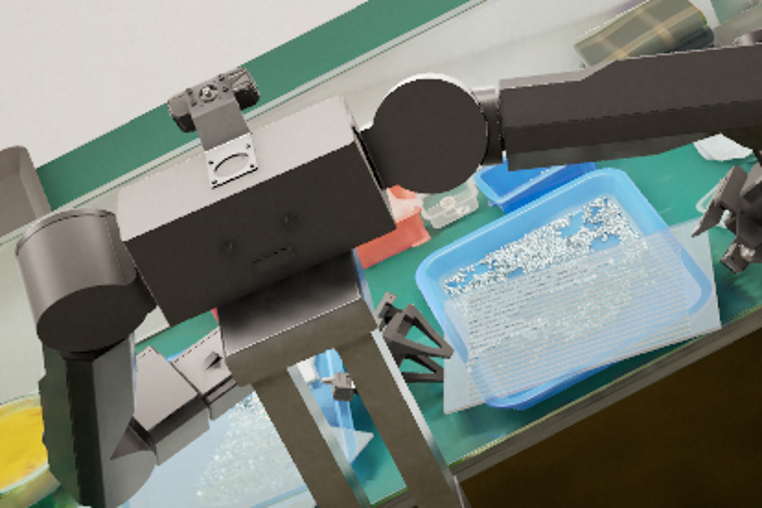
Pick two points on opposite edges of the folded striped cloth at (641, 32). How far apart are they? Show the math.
True span ≈ 16.2 cm
Edge pixels: (583, 62), (695, 6)
Apparent span = √((695 - 583)² + (62 - 6)²) = 125 px
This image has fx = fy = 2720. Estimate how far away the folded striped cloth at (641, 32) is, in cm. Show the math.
Depth = focal length × true span / apparent span = 2720 × 16.2 / 125 = 352.5 cm
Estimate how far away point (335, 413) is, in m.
3.334
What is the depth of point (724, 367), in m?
4.468
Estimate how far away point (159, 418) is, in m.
3.137
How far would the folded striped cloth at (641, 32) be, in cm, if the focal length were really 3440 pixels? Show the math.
Depth = focal length × true span / apparent span = 3440 × 16.2 / 125 = 445.8 cm
